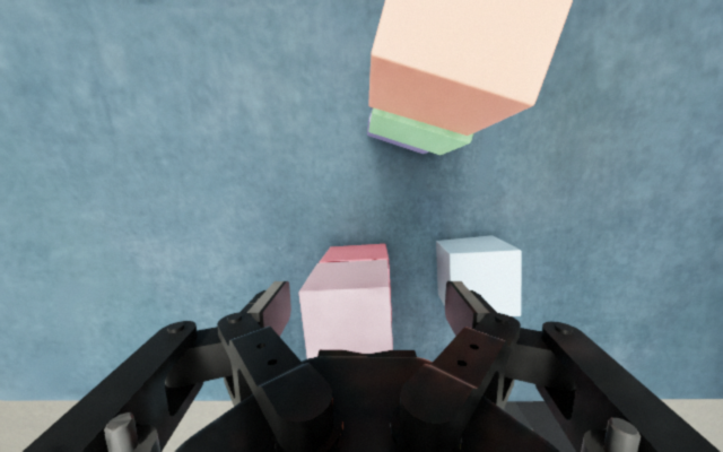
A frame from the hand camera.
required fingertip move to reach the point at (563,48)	21.0 centimetres to the right, 20.1 centimetres up and 18.0 centimetres forward
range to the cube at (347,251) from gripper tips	15.5 centimetres
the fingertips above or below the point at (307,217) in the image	below
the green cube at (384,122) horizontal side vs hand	right
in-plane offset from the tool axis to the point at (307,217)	7.4 centimetres to the left and 1.5 centimetres up
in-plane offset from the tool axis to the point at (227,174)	17.1 centimetres to the left and 6.7 centimetres up
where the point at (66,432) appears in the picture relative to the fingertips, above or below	below
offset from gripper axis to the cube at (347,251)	2.3 centimetres to the left and 1.9 centimetres down
